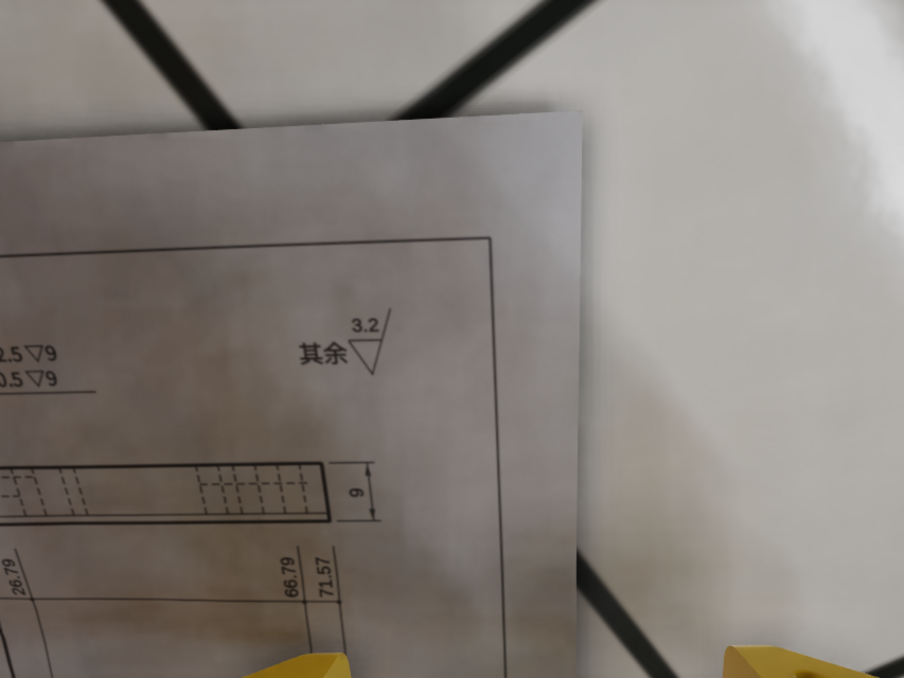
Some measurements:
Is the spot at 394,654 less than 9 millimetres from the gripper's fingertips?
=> no
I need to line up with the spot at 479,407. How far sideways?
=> left: 7 millimetres
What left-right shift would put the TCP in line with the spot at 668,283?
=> right: 15 millimetres
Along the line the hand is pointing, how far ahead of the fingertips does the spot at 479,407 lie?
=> approx. 10 millimetres
